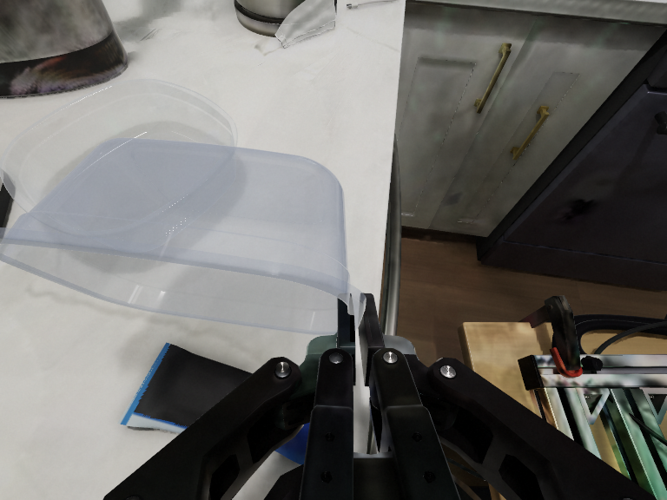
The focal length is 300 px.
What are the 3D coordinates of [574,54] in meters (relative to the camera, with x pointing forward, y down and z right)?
(0.632, -0.408, 0.502)

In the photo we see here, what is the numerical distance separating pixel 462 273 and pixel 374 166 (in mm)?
1099

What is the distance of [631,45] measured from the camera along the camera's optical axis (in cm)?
60.4

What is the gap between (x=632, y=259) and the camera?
1086 mm

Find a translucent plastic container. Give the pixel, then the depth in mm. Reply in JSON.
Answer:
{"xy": [157, 226], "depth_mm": 106}

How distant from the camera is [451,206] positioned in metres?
1.089

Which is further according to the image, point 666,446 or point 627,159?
point 627,159

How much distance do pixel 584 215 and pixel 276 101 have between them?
3.336ft

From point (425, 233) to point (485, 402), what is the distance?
1.343 metres

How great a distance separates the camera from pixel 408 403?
0.293ft

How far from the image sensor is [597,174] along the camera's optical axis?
31.41 inches

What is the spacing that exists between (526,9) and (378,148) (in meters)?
0.515

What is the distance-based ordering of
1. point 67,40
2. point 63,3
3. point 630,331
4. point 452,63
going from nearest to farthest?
point 63,3
point 67,40
point 630,331
point 452,63

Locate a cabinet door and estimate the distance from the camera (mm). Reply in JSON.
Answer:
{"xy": [528, 139], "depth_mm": 781}

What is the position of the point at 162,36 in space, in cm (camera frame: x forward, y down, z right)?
(43.8, -30.9, -24.6)

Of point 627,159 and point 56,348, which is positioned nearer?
point 56,348

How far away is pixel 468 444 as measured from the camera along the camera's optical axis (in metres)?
0.101

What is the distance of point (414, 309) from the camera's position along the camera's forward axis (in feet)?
3.917

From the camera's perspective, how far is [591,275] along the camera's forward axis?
47.67 inches
